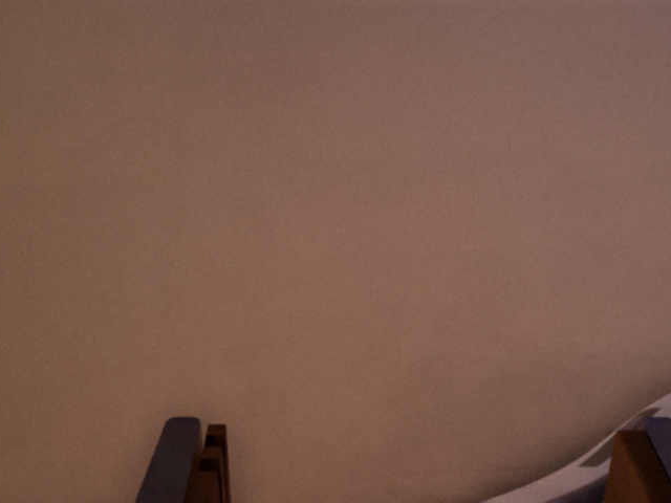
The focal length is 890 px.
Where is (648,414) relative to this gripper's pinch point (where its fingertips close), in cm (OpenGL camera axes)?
(3.8, 0.2, -3.0)

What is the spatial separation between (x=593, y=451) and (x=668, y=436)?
0.133 ft

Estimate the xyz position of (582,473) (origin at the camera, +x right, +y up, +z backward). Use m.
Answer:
(0.036, -0.033, -0.131)

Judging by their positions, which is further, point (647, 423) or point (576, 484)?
point (576, 484)

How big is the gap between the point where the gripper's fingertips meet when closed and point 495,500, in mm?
37

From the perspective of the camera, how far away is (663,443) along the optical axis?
9.9 centimetres

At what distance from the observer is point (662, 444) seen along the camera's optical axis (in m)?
0.098

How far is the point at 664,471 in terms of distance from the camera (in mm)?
95

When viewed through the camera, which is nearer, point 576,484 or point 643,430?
point 643,430

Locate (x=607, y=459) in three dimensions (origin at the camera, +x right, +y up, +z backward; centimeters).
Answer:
(4.0, -3.1, -13.1)

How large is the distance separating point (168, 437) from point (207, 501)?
1.2 cm

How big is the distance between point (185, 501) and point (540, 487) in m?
0.064

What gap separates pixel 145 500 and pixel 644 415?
0.081 metres

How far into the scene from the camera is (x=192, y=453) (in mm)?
97

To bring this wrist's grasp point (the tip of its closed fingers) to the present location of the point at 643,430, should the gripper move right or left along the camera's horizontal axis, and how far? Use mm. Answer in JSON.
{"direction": "right", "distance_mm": 25}

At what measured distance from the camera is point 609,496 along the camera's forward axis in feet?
0.342

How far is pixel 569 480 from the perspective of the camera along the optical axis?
13.0 cm

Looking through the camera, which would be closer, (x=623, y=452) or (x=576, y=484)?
(x=623, y=452)

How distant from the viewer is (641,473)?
0.095 metres

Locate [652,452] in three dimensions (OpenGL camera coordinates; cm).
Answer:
(3.5, -2.2, -9.8)

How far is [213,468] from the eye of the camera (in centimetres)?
9.6

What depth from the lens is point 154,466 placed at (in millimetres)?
95

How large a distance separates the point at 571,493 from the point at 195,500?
0.057 meters
